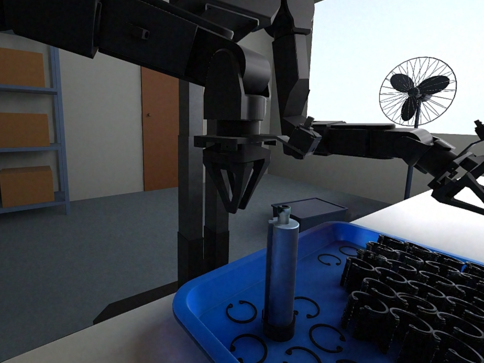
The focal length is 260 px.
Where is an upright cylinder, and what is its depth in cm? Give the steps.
Pixel: (276, 249)
Edges: (277, 326), (284, 204)
Size in the image = √((284 − 277)² + (326 − 204)²) = 122 px
Actual size ≈ 12.5 cm
Depth = focal length × actual size / size in the image = 260 × 12.5 / 122 = 26.6 cm
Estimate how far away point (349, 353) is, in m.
0.256
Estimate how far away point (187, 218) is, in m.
0.767
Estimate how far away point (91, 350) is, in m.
0.255
